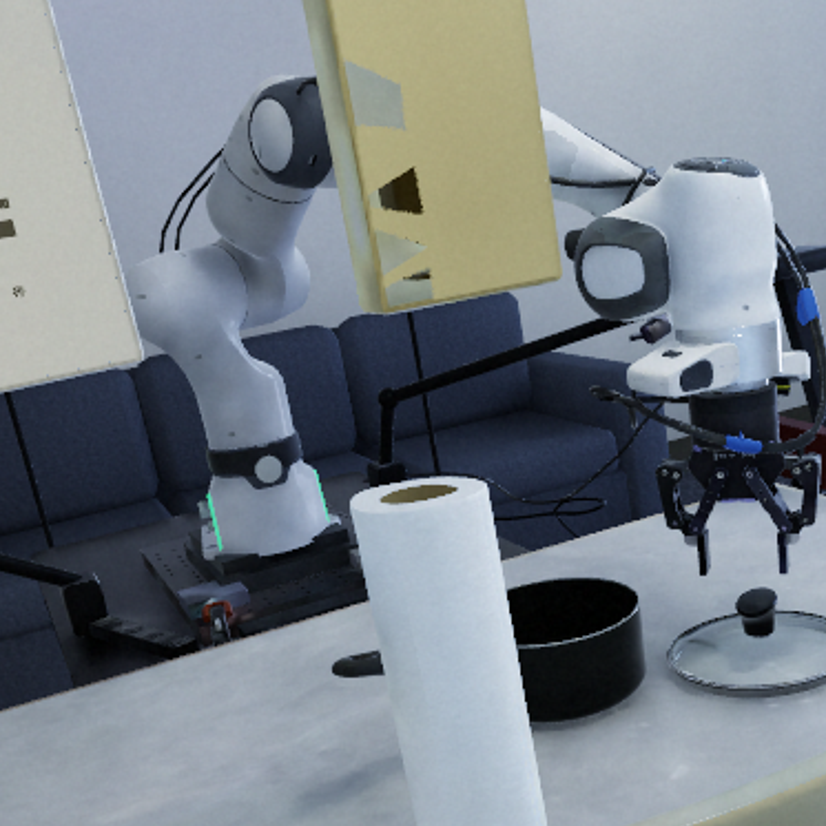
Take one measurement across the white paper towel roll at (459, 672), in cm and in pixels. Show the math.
Actual size ≈ 8.1 cm
Endpoints: (387, 687), (518, 660)
Size in pixels = √((518 - 387)² + (687 - 660)²) = 134 px
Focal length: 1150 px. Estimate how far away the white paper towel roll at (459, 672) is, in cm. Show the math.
Depth = focal length · actual size / size in pixels = 1150 · 8.1 / 134 = 69.5 cm
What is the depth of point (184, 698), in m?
1.180
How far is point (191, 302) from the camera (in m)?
1.359
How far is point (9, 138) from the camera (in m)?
0.333
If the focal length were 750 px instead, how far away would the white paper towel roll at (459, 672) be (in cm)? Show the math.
Depth = focal length · actual size / size in pixels = 750 · 8.1 / 134 = 45.3 cm
